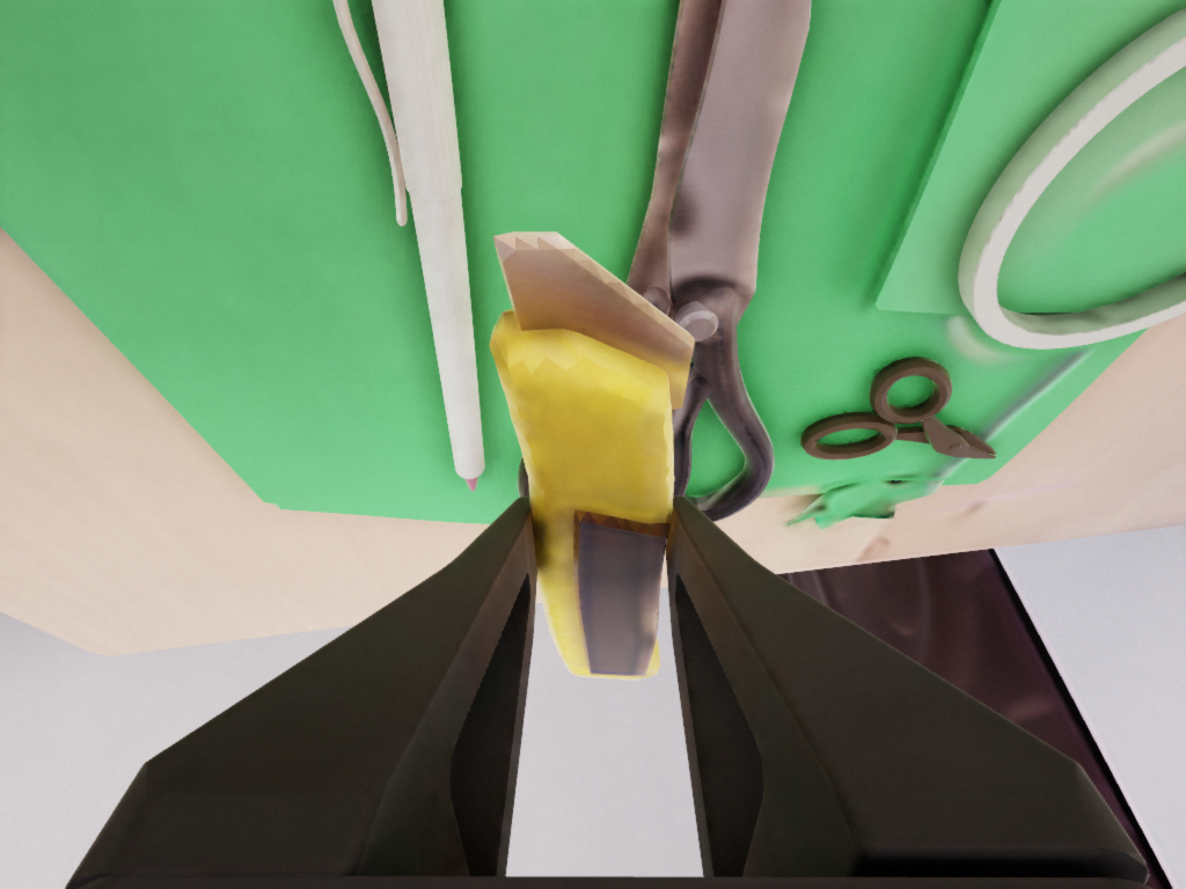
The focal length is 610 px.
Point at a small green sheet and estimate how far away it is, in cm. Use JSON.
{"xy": [1054, 53], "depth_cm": 11.1}
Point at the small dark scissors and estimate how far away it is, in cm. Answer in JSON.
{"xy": [887, 428], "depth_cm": 20.2}
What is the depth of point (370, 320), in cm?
14.8
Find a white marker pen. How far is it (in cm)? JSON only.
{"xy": [447, 276], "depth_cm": 12.8}
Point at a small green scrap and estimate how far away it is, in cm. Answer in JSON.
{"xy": [884, 492], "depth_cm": 25.0}
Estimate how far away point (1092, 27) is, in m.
0.108
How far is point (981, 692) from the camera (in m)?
0.644
